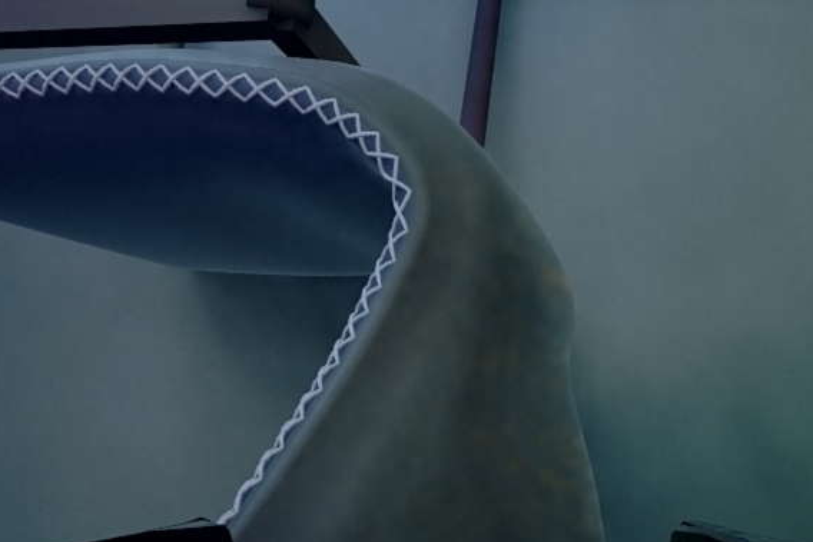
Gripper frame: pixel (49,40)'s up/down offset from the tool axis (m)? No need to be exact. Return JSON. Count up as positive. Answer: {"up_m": 0.06}
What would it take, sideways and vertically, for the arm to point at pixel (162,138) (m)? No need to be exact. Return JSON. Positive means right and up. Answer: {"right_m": -0.13, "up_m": 0.02}
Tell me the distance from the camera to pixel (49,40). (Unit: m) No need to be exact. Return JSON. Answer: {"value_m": 0.32}
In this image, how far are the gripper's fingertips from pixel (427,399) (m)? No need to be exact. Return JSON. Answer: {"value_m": 0.11}
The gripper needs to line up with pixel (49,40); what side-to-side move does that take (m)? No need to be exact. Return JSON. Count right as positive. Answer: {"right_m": -0.21}
